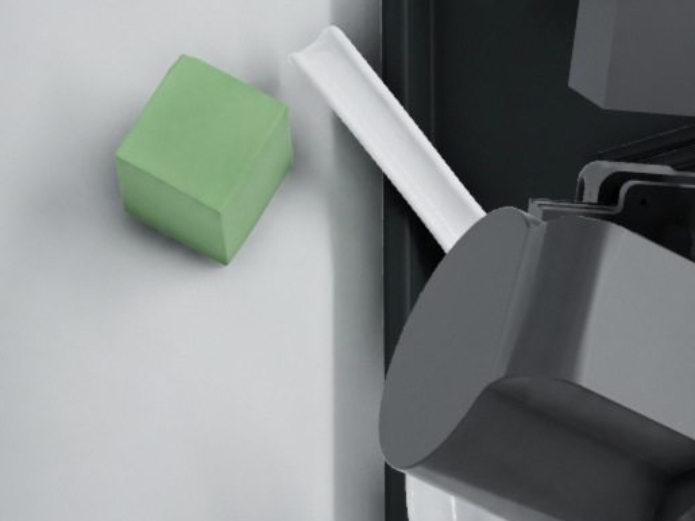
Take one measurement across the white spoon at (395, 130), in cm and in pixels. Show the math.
True span ≈ 1.4 cm
Endpoints: (368, 153), (411, 118)
Span in the image = sqrt((411 - 368)^2 + (153 - 118)^2) = 55 px
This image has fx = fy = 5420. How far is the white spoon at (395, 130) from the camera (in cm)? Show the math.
Depth = focal length * true span / span in the image = 5420 * 1.4 / 55 = 138.0 cm
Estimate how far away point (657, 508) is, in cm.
106.8
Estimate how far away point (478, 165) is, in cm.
137.9
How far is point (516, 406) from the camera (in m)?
1.050
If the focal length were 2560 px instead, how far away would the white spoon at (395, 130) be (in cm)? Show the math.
Depth = focal length * true span / span in the image = 2560 * 1.4 / 55 = 65.2 cm
